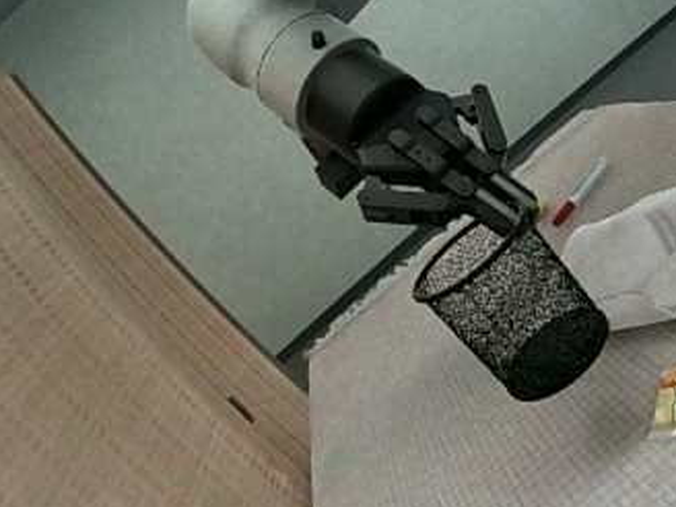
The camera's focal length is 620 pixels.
From where the picture was taken, the black mesh pen holder at (563, 367) is about 14.2 in away.
The spot at pixel (475, 161) has a depth from the camera of 15.3 in.
The spot at pixel (501, 209) has a depth from the camera of 14.7 in.
The black mesh pen holder at (563, 367) and the spot at pixel (501, 209) sit about 4.2 in from each other.
The actual distance between the spot at pixel (479, 205) and the spot at pixel (487, 130) is close to 2.2 in.
